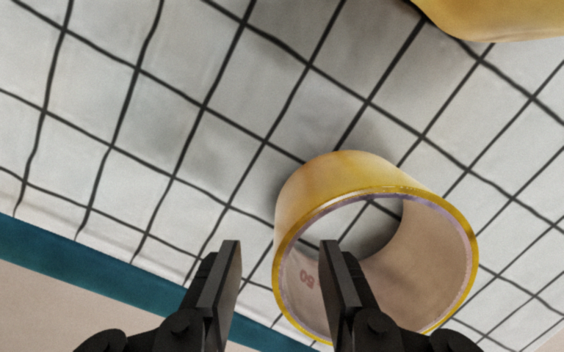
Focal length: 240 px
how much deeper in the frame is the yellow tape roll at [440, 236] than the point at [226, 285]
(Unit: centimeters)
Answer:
3.1 cm
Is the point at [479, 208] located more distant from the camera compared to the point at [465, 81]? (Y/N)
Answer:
Y
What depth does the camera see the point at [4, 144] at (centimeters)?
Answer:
14.0 cm
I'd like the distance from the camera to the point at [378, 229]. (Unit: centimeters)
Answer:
15.9 cm
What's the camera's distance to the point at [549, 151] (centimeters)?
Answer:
14.1 cm
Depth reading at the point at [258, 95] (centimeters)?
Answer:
13.0 cm
